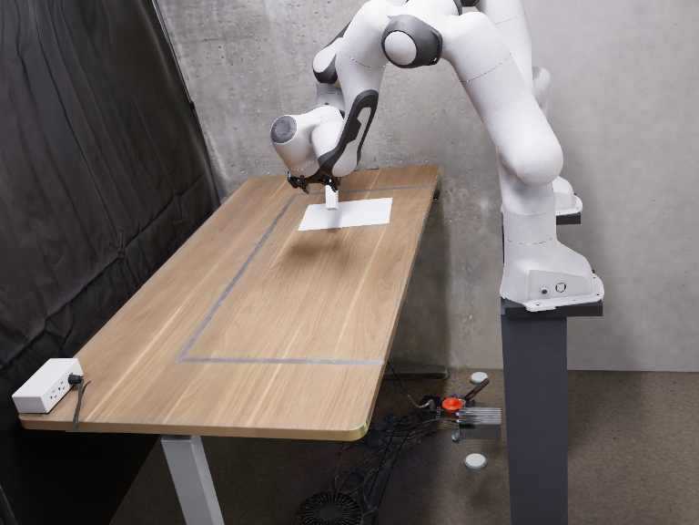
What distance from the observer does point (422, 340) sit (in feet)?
9.57

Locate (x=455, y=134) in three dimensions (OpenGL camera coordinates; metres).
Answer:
(0.373, 0.450, -2.520)

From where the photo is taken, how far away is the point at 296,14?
97.01 inches

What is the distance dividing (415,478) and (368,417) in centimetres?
117.3

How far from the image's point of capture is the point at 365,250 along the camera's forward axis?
1991mm

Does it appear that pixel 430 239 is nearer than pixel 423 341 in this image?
Yes

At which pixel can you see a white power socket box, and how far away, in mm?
(33, 395), 1448 mm

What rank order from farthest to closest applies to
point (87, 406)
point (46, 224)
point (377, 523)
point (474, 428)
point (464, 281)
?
point (464, 281) > point (377, 523) > point (474, 428) > point (46, 224) > point (87, 406)

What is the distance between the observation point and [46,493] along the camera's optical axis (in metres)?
1.62

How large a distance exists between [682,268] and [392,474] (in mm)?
1253

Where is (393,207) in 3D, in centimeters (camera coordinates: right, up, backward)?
(13.9, 17.4, -225.9)

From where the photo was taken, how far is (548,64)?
7.714ft

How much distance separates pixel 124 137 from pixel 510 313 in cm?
131.4

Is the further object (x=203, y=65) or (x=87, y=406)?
(x=203, y=65)

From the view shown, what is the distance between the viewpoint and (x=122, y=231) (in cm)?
209.0

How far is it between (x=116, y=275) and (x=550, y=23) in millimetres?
1553

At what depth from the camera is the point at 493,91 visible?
4.534 feet

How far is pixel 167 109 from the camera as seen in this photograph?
8.143ft

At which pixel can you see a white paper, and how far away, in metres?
(341, 219), 2.222 metres
